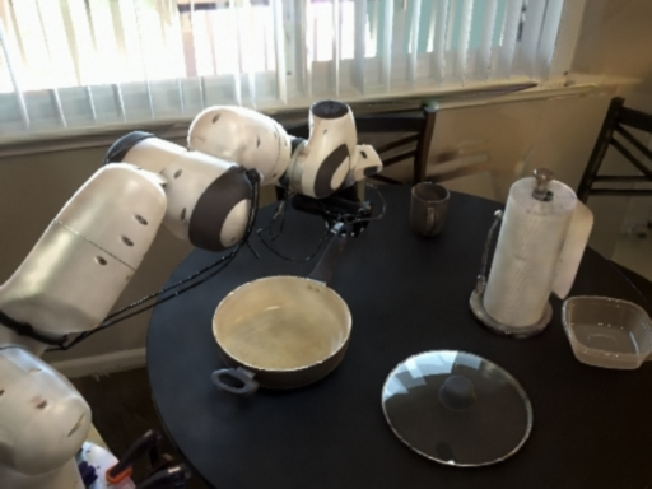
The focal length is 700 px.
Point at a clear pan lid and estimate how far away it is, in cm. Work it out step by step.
Location: (453, 424)
Opposite edges: (382, 408), (531, 408)
Size in the image = 531 − 382 = 149 px
Actual size ≈ 26.6 cm
Distance = focal length × actual size ÷ size in the image = 700 × 26.6 ÷ 149 = 125.0 cm
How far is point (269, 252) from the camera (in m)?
1.626
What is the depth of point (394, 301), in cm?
149.6
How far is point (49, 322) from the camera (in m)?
0.790
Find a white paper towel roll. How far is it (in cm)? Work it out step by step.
Location: (539, 273)
Opposite edges: (521, 327), (557, 181)
Size in the image = √((557 − 521)² + (327 − 181)²) = 150 px
Actual size ≈ 30.2 cm
Distance = focal length × actual size ÷ size in the image = 700 × 30.2 ÷ 150 = 140.9 cm
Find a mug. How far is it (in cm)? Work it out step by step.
Location: (432, 218)
Opposite edges: (427, 235), (431, 182)
Size in the image = √((431 − 427)² + (235 − 182)²) = 53 px
Actual size ≈ 12.9 cm
Distance = focal length × actual size ÷ size in the image = 700 × 12.9 ÷ 53 = 170.4 cm
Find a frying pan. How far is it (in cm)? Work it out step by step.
Location: (290, 347)
Opposite edges: (216, 309), (350, 311)
Size in the image = √((350 − 216)² + (311 − 309)²) = 134 px
Actual size ≈ 26.1 cm
Distance = focal length × actual size ÷ size in the image = 700 × 26.1 ÷ 134 = 136.3 cm
